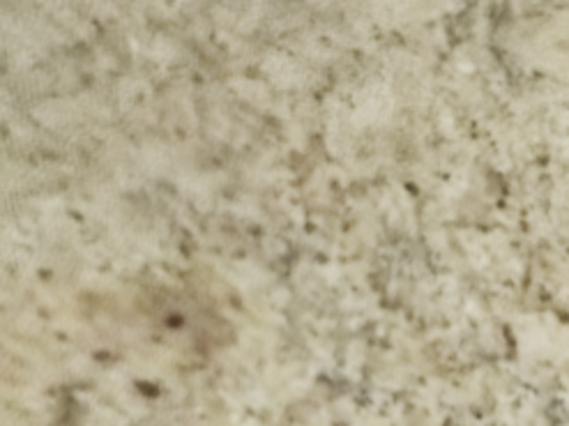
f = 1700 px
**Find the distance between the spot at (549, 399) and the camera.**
79.5 cm

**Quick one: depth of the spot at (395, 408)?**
79.0 cm

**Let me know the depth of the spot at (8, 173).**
84.3 cm

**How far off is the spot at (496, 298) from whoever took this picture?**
82.0 cm

